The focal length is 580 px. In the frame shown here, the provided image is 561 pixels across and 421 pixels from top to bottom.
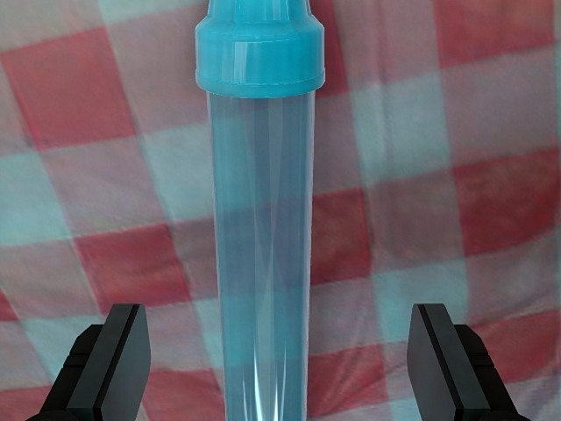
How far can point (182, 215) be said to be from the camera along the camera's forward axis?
180 millimetres

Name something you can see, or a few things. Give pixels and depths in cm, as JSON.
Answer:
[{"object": "toy water gun", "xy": [269, 42], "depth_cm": 12.5}]

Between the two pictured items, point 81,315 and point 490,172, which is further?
point 81,315

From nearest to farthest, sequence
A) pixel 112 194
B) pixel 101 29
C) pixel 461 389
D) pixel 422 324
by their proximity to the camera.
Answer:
1. pixel 461 389
2. pixel 422 324
3. pixel 101 29
4. pixel 112 194

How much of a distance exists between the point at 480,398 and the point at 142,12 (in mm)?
125

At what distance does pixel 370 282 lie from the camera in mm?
191

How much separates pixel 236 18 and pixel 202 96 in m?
0.04

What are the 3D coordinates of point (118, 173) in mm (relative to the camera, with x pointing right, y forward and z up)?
(-49, 174, 11)

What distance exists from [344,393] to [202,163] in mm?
103

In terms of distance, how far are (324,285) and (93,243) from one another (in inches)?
2.99

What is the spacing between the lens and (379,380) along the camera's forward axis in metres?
0.21

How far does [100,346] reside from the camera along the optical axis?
127mm

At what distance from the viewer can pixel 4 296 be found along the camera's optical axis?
0.20 metres

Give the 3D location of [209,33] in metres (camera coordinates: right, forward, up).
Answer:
(-0.016, 0.129, 0.039)

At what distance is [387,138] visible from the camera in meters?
0.17

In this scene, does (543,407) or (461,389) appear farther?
(543,407)

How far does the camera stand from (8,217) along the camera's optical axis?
0.594 ft

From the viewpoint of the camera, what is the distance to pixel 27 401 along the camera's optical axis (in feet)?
0.71
